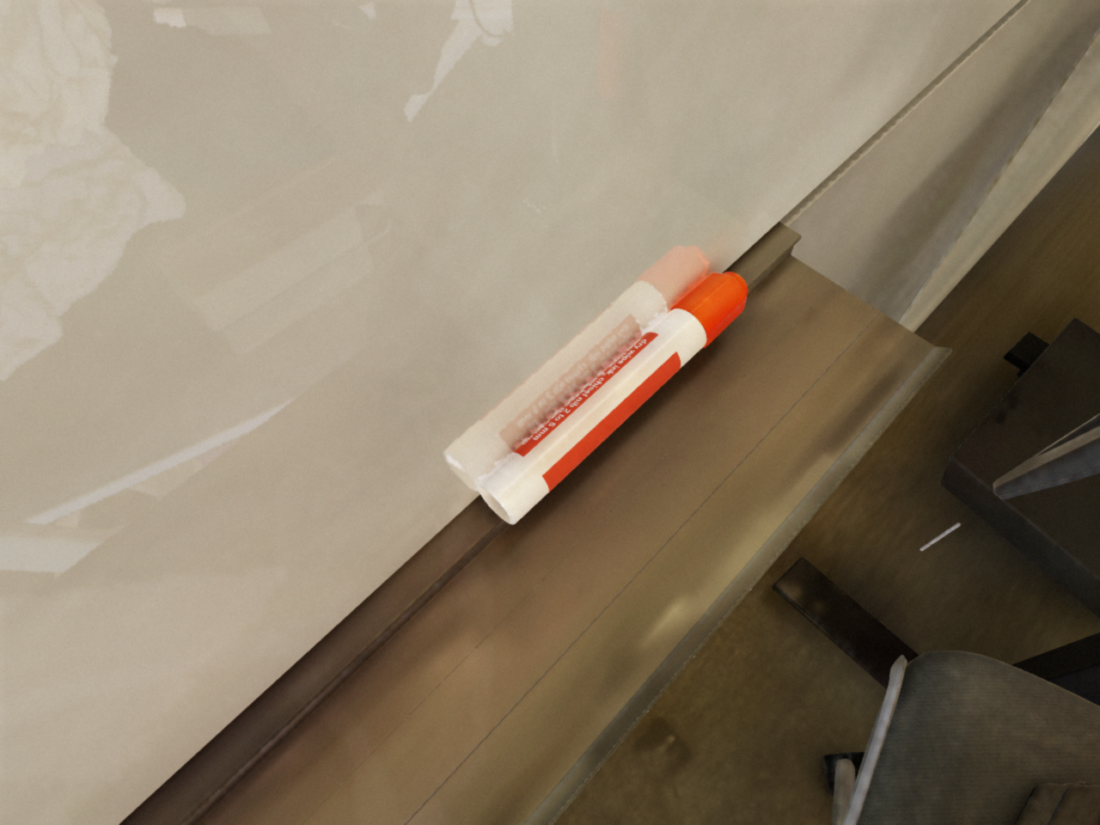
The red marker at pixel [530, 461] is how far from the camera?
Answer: ~223 millimeters.
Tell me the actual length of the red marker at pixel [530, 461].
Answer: ~92 millimeters.
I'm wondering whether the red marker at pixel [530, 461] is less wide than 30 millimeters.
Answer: Yes.
